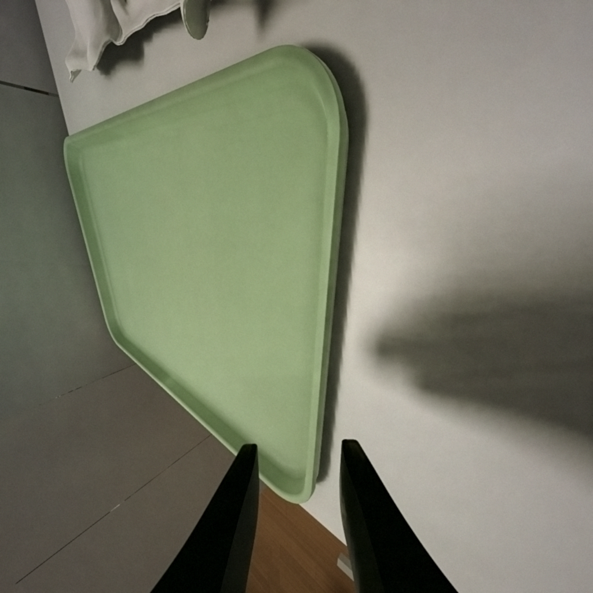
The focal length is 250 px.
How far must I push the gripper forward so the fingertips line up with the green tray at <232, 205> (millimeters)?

Measured along the approach axis, the fingertips are short of the green tray at <232, 205> by 95 mm.

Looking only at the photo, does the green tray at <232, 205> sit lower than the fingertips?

No.

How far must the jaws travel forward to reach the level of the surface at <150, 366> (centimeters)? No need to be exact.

In the gripper's forward direction, the gap from the tips to the surface at <150, 366> measures 20 cm.

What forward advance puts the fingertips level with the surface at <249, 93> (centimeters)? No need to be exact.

In the gripper's forward direction, the gap from the tips to the surface at <249, 93> measures 7 cm.

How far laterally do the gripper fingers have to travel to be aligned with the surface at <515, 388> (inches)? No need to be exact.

Lining my fingers up with the surface at <515, 388> takes a sideways move of 3 in to the right.

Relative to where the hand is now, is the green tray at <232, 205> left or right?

The green tray at <232, 205> is positioned to the gripper's left.

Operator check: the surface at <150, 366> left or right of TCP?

Horizontally, the surface at <150, 366> is offset from the gripper to the left.

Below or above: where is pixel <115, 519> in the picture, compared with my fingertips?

Pixel <115, 519> appears below the fingertips in the picture.

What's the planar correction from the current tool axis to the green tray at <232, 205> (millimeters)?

In the gripper frame, pointing the fingers straight at the green tray at <232, 205> calls for a shift of 41 mm to the left and 91 mm up.

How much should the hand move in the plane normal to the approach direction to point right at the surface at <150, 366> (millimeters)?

To center the surface at <150, 366> on the tool axis, the gripper moves 181 mm to the left and 89 mm down.

